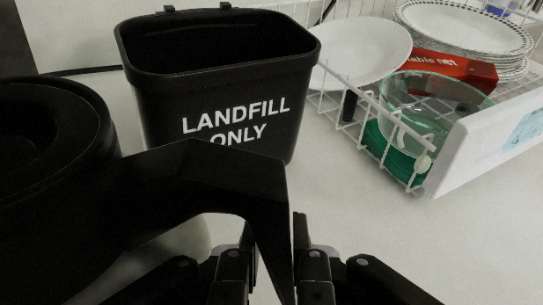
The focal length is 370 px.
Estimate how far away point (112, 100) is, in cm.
53.7
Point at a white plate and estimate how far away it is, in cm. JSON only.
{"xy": [497, 31], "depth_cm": 76.2}
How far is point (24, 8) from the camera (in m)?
0.499
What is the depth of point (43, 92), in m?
0.157
